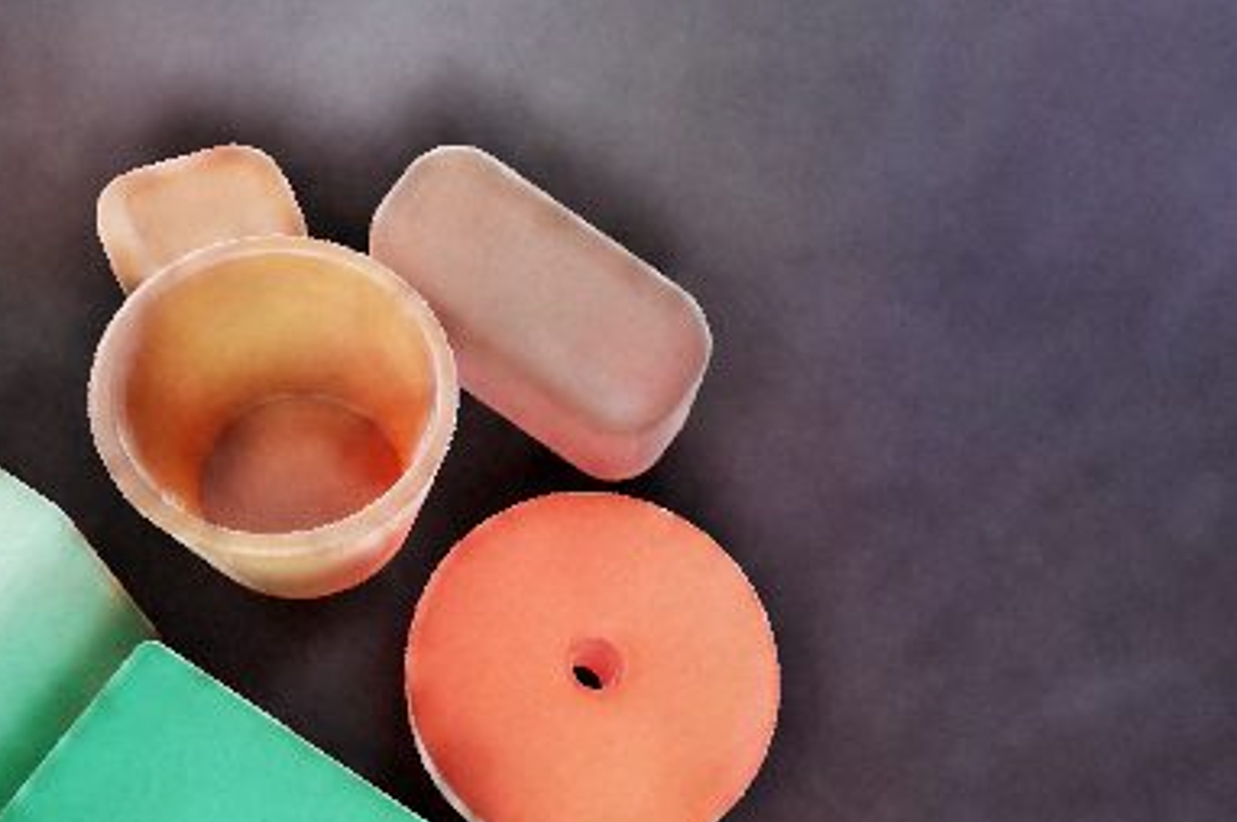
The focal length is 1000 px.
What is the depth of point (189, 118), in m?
0.11
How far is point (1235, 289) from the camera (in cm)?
7.8
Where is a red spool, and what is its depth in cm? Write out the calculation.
Position in the image: (578, 804)
Opposite edges: (411, 722), (769, 632)
Apparent size = √((769 - 411)² + (722 - 632)²) = 369 px
Real size ≈ 3.4 cm
Distance from the camera = focal length · real size / apparent size = 1000 · 3.4 / 369 = 9.2 cm
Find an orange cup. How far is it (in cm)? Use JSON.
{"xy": [280, 467], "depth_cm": 10.5}
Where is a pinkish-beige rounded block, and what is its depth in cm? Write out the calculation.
Position in the image: (448, 231)
Opposite edges: (379, 204), (686, 417)
Apparent size = √((686 - 379)² + (417 - 204)²) = 374 px
Real size ≈ 3.5 cm
Distance from the camera = focal length · real size / apparent size = 1000 · 3.5 / 374 = 9.4 cm
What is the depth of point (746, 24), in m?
0.10
